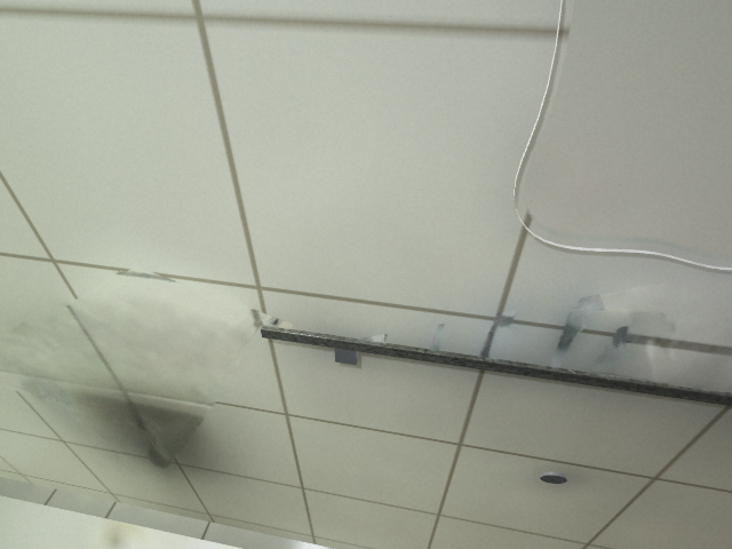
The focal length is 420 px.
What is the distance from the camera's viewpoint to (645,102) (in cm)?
31.7

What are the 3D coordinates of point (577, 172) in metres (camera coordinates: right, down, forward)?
(0.182, -0.088, 0.360)

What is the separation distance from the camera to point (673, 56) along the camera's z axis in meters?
0.295

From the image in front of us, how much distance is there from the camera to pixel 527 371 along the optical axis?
518 mm

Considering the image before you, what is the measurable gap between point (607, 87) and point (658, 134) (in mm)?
59

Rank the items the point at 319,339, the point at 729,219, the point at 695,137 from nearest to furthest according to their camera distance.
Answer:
the point at 695,137 → the point at 729,219 → the point at 319,339

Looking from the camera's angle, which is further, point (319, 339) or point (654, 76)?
point (319, 339)

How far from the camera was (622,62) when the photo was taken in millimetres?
303

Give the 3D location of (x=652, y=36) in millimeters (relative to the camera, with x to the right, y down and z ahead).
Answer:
(199, -166, 290)

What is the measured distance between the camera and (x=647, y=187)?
35.7 centimetres

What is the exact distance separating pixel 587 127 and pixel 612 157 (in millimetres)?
36

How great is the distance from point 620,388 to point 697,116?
327 mm

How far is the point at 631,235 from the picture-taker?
0.388 meters

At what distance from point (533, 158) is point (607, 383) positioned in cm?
31.3

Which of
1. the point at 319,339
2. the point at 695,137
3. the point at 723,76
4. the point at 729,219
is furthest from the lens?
the point at 319,339

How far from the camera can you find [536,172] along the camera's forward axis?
36.6cm

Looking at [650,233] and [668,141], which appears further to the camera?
[650,233]

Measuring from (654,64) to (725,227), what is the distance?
168 millimetres

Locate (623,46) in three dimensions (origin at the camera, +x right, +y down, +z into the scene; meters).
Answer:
(0.183, -0.162, 0.297)

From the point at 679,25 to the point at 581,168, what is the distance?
0.111 metres

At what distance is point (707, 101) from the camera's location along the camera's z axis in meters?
0.309

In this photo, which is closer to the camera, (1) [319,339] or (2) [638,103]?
(2) [638,103]

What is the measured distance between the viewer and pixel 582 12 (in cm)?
28.8
